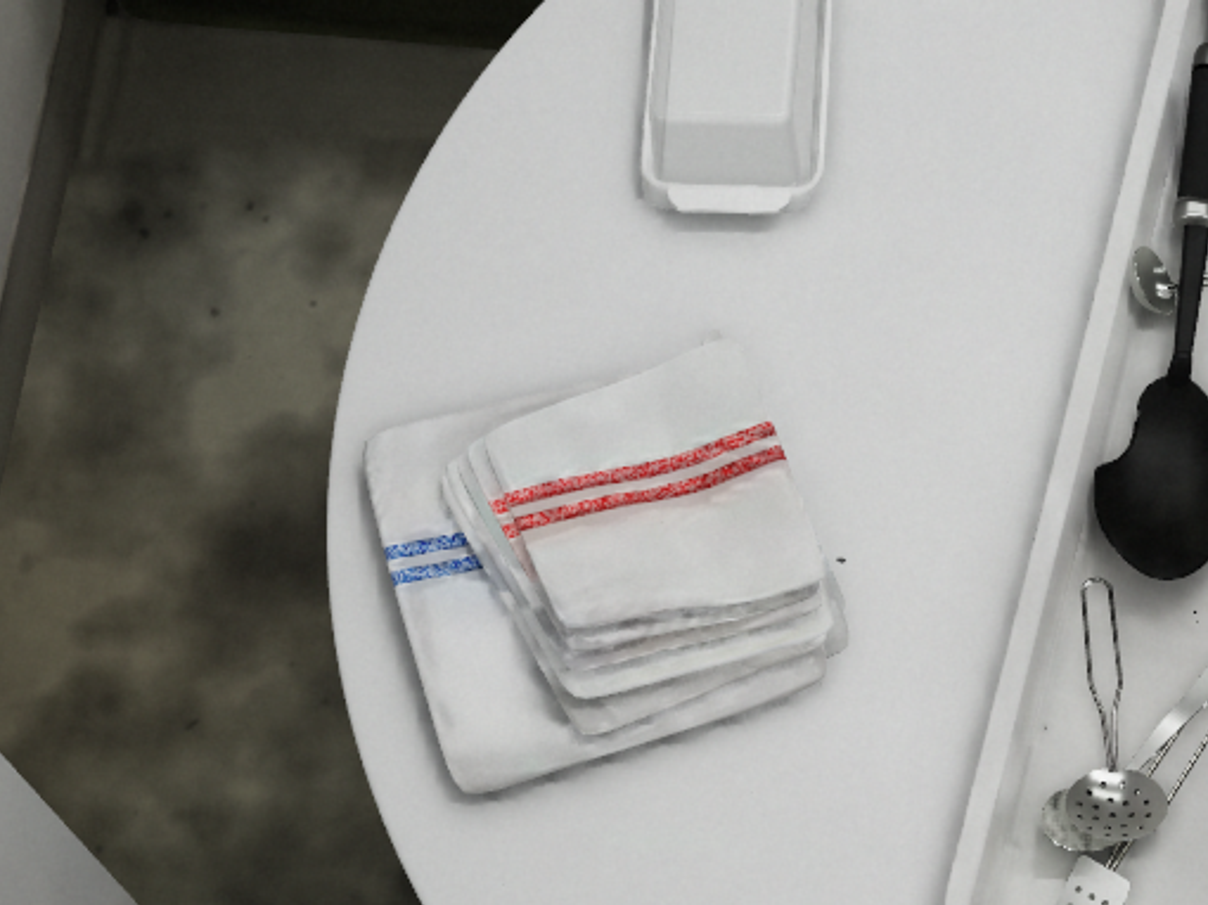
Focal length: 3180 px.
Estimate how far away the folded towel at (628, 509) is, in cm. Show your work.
True span ≈ 17.0 cm
Endpoints: (582, 394), (702, 693)
Span in pixels = √((702 - 582)² + (693 - 394)²) = 322 px
Distance from the camera = focal length × true span / span in pixels = 3180 × 17.0 / 322 = 167.9 cm
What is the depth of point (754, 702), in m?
1.598
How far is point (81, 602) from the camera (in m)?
2.416
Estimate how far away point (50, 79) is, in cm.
248.7
